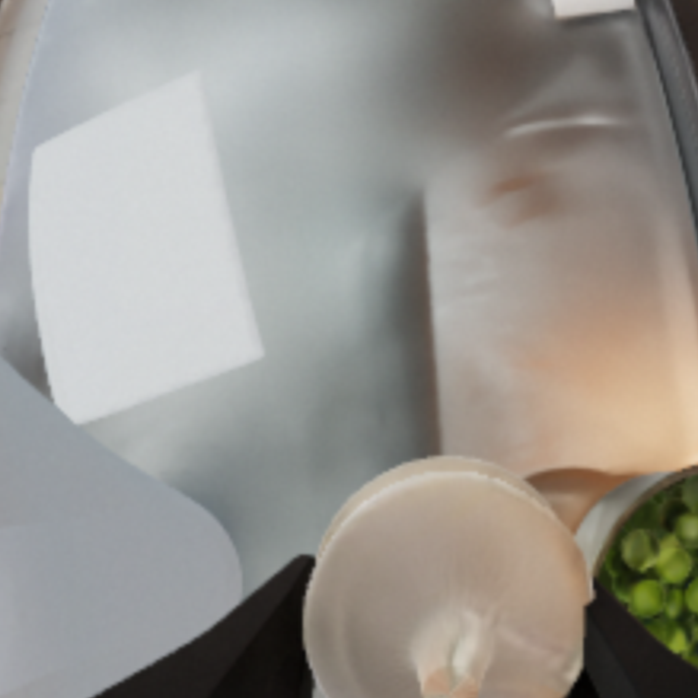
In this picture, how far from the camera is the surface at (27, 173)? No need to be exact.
Roughly 52 cm from the viewpoint.

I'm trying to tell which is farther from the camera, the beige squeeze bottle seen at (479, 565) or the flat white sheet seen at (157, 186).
The flat white sheet sits farther back.

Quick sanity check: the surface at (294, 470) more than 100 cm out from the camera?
no

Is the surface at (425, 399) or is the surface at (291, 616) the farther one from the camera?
The surface at (425, 399), it's more distant.

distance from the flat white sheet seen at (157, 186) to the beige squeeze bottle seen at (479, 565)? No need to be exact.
Roughly 46 cm.

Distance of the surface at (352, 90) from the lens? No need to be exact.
I'd say 47 cm.

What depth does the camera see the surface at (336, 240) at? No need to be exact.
Close to 45 cm.

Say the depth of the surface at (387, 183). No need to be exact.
I'd estimate 45 cm.

